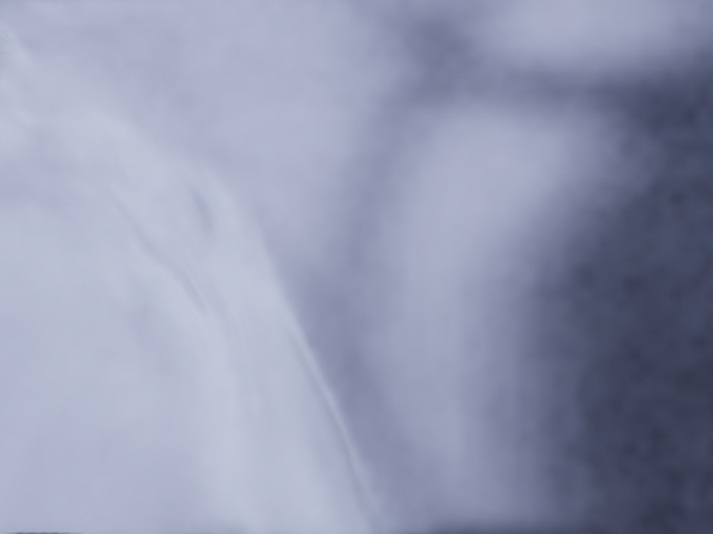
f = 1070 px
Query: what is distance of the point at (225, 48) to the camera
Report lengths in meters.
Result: The point at (225, 48) sits about 0.166 m away.
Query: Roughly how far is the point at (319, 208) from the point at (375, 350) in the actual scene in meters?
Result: 0.024 m
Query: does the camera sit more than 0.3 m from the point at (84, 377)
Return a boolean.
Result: False
